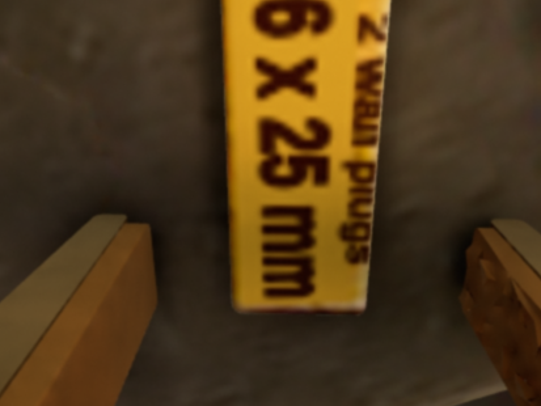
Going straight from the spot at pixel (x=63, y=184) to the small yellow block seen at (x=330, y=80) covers 3.8cm.
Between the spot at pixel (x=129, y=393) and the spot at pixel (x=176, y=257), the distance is 2.6cm.
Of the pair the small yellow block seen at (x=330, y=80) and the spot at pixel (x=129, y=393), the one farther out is the spot at pixel (x=129, y=393).
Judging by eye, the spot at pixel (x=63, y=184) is 6.8cm from the camera.
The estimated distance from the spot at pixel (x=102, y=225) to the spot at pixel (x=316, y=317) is 3.3cm.
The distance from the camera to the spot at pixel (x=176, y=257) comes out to 7.1cm.
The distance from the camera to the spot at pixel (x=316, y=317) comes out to 7.5cm.
